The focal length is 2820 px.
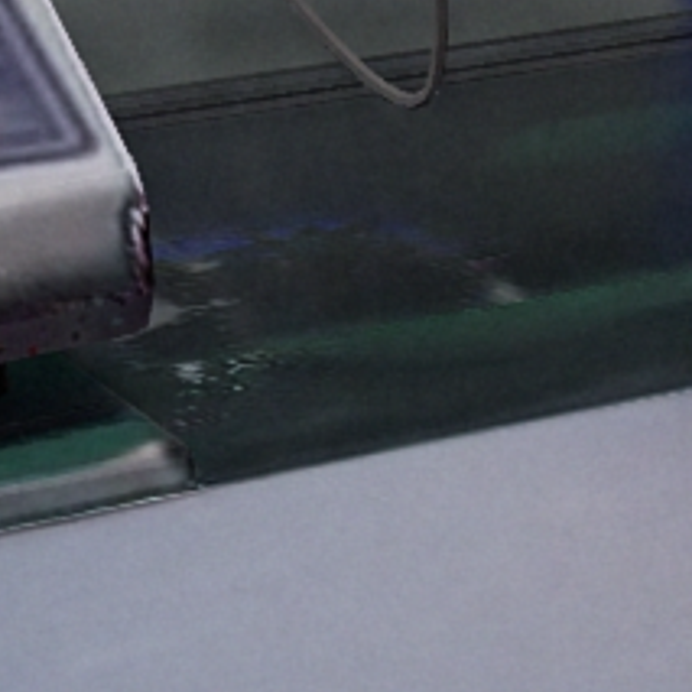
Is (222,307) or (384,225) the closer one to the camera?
(222,307)

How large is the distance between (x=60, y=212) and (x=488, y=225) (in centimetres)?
33.8

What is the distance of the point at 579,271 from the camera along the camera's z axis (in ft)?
2.636

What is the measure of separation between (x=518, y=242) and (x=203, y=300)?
10.2cm

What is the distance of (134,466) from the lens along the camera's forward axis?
21.12 inches

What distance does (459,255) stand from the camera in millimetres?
834

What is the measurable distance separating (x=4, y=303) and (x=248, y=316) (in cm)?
24.4

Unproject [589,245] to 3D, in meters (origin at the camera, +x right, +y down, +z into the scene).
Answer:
(0.072, -0.030, 0.833)

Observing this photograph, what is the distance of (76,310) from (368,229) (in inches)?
13.16

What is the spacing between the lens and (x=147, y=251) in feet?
1.825

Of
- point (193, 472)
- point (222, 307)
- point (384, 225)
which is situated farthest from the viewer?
point (384, 225)

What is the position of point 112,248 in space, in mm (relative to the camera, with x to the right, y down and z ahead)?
(-45, -19, 550)

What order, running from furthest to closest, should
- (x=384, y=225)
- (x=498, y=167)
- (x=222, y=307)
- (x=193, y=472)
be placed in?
(x=498, y=167)
(x=384, y=225)
(x=222, y=307)
(x=193, y=472)

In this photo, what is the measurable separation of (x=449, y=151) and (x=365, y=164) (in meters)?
0.032

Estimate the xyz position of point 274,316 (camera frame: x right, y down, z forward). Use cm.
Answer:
(-2.0, -0.8, 78.1)

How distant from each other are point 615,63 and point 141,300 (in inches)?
23.82

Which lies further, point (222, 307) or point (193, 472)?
point (222, 307)

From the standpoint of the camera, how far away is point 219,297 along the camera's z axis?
807 mm

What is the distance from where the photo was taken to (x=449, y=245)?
84.7 centimetres

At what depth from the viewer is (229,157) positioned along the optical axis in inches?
39.61

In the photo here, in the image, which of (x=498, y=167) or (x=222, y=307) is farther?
(x=498, y=167)

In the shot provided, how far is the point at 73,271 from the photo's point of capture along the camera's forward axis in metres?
0.547

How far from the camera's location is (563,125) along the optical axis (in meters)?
1.017
